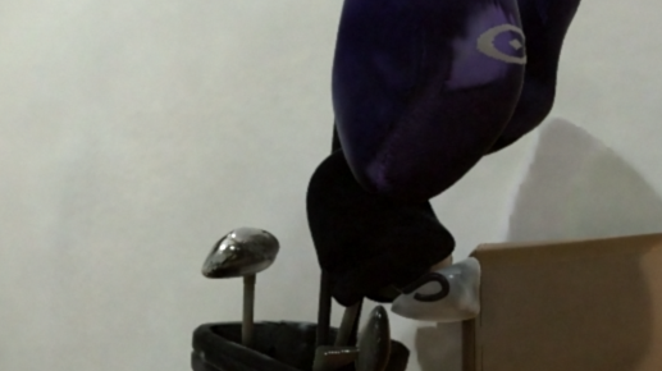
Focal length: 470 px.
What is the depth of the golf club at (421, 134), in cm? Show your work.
Physical size ≈ 9.5 cm
Opposite edges: (334, 118), (490, 148)
Size in the image = √((490 − 334)² + (148 − 118)²) = 159 px
Distance from the camera = focal length × physical size / size in the image = 470 × 9.5 / 159 = 28.1 cm
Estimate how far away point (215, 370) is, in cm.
37.1
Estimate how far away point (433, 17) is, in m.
0.20
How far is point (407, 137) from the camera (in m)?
0.24
